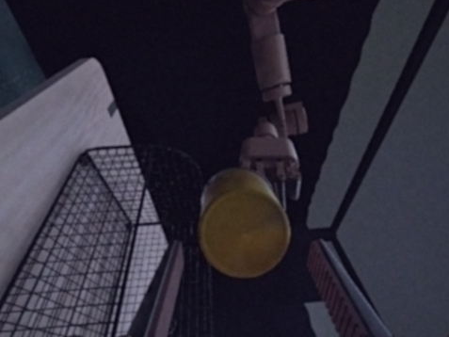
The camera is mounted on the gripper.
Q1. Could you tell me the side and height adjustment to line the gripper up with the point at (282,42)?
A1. 104 mm to the right, 171 mm up

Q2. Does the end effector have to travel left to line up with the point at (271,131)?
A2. No

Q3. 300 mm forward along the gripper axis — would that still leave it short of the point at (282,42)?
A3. Yes

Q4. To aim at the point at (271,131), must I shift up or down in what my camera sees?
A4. Up

